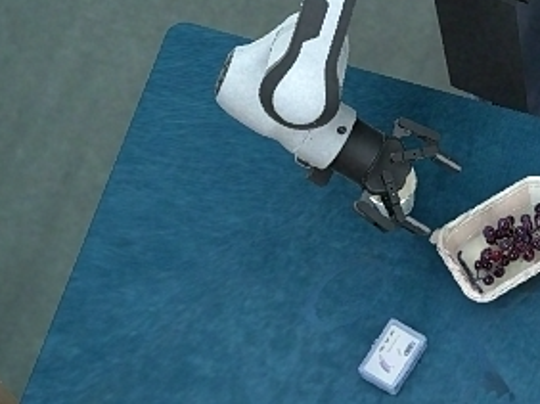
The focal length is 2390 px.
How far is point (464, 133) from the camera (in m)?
3.410
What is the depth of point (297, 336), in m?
3.307
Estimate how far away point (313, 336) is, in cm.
330.6
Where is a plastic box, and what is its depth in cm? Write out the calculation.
Pixel: (397, 357)
Edges: (374, 384), (411, 328)
Size in the image = √((411 - 374)² + (384 - 328)²) = 67 px
Physical size ≈ 9.2 cm
Depth = focal length × physical size / size in the image = 2390 × 9.2 / 67 = 328.2 cm
